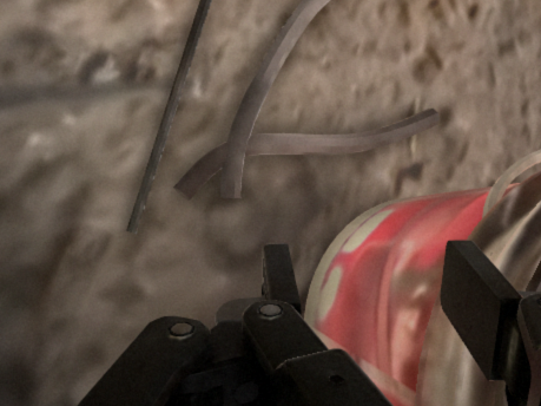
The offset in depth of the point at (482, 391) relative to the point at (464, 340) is 3.8 cm.
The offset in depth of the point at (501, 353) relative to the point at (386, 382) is -12.2 cm.
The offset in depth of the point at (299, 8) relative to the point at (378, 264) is 6.9 cm.
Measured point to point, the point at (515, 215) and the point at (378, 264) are 8.3 cm apart.
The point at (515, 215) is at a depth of 22.7 cm.
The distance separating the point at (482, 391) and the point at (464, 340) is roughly 4.9 cm.
